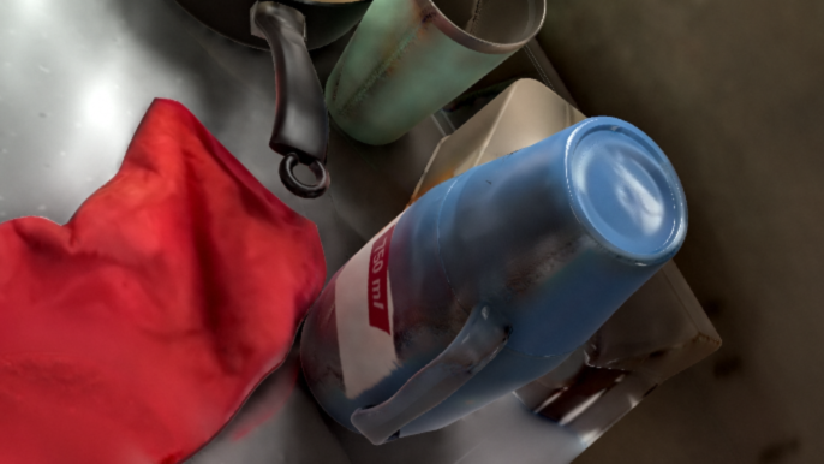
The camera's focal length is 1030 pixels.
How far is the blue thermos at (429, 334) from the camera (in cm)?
52.0
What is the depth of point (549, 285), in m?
0.428
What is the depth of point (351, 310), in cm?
52.1
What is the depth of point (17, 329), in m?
0.503
